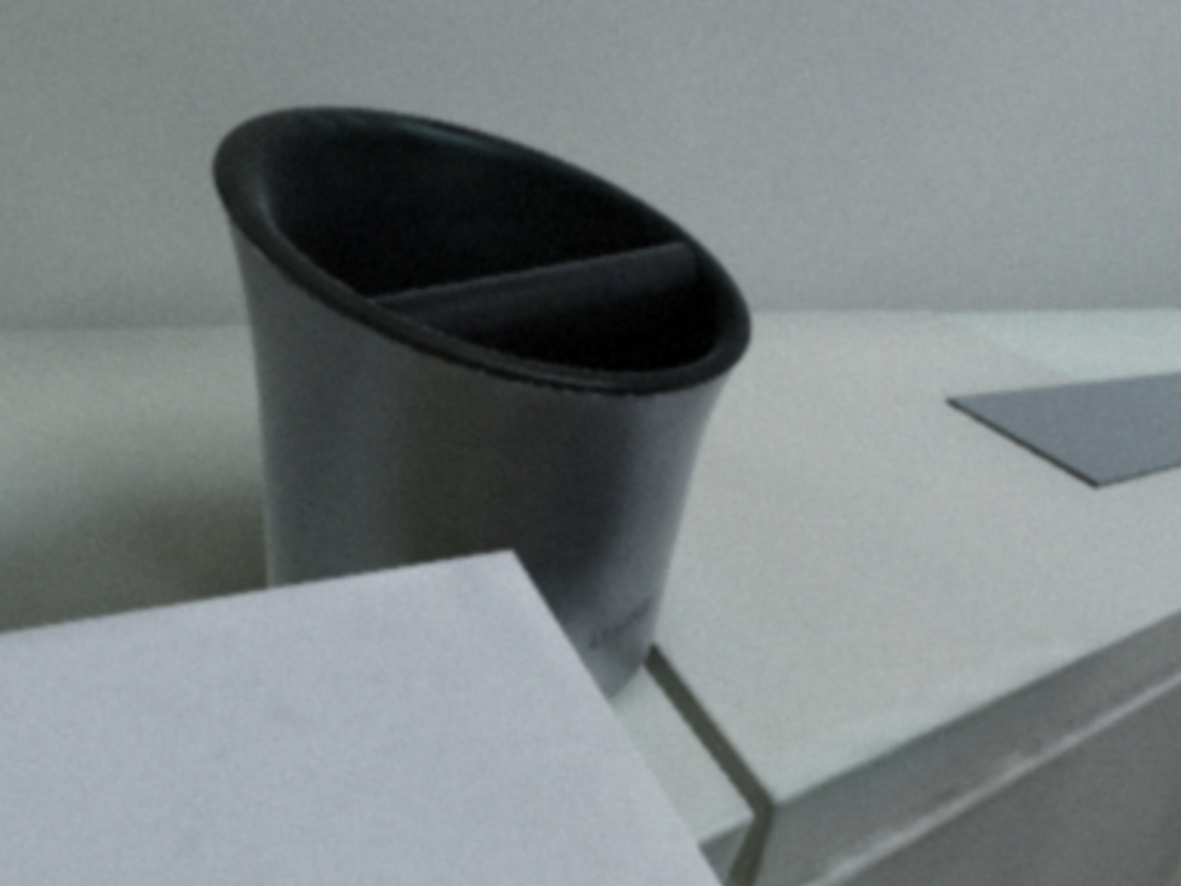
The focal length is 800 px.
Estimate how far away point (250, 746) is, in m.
0.104
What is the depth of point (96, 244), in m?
0.470
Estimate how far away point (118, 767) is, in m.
0.098
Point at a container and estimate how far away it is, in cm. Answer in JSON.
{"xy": [521, 229], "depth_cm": 33.6}
